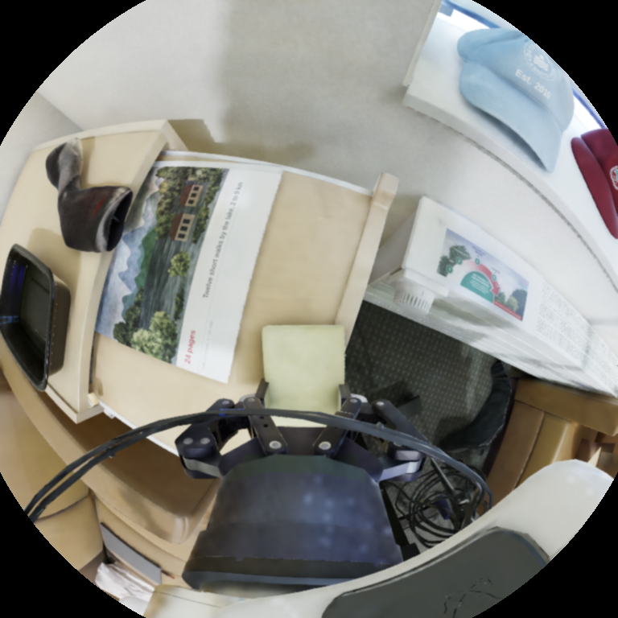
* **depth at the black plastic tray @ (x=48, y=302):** 18 cm
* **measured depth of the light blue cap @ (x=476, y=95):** 13 cm
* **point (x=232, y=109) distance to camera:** 26 cm
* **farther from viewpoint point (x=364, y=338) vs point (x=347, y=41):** point (x=364, y=338)
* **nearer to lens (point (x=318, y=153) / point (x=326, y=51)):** point (x=326, y=51)
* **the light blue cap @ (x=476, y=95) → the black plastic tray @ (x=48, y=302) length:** 55 cm
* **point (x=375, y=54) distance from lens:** 12 cm
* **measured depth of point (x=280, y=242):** 22 cm
